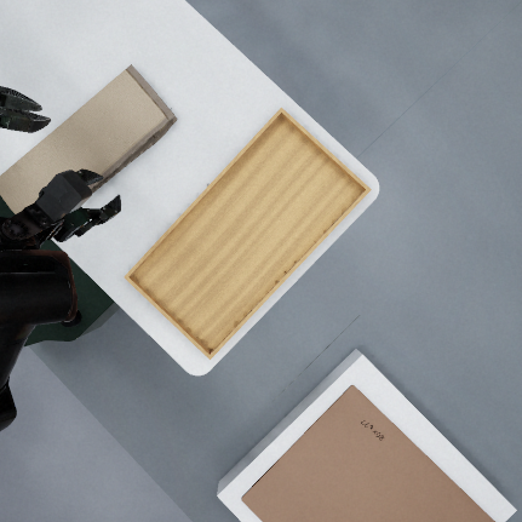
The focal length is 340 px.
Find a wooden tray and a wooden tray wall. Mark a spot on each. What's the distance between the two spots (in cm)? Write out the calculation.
Wooden tray: at (275, 217), depth ≈ 73.9 cm
Wooden tray wall: at (338, 164), depth ≈ 71.6 cm
Difference across the image ≈ 17.1 cm
Depth difference = 73.9 − 71.6 = 2.3 cm
Straight-line distance = √(difference across the image² + depth difference²) = √(17.1² + 2.3²) = 17.3 cm
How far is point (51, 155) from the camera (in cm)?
75.3
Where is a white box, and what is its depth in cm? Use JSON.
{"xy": [454, 462], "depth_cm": 139.2}
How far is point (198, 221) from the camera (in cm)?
74.7
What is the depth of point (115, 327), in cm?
155.7
